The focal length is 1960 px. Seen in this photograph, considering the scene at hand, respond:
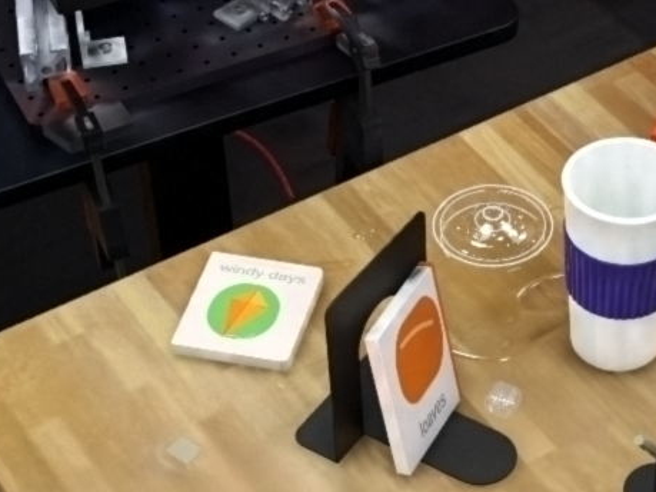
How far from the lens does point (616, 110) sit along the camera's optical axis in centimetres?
165.5

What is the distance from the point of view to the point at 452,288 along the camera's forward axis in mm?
1508

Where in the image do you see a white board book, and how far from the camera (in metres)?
(240,321), 1.480 metres

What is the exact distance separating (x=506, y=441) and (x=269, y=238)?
0.284m

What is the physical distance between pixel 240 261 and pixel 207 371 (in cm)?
10.8

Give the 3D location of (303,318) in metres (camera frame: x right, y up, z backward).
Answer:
(-0.018, -0.054, -1.478)

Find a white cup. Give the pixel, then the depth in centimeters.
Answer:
(618, 253), 134.3 centimeters

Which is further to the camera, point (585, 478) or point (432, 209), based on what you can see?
point (432, 209)

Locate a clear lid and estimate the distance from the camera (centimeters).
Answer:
(502, 245), 152.0 centimeters

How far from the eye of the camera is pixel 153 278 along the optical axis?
1.537 m

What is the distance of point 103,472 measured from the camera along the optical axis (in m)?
1.394

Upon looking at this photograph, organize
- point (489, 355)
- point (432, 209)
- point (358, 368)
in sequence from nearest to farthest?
point (358, 368) < point (489, 355) < point (432, 209)

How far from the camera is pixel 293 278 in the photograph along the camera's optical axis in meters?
1.511

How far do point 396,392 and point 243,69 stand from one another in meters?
0.465

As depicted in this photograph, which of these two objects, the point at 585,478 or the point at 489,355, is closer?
the point at 585,478

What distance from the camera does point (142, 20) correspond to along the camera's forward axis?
5.759 feet

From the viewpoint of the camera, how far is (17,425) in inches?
56.35

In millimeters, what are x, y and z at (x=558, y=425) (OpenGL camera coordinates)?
(165, -129, -1402)

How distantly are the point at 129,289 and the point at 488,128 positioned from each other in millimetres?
339

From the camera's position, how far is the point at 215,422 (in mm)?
1422
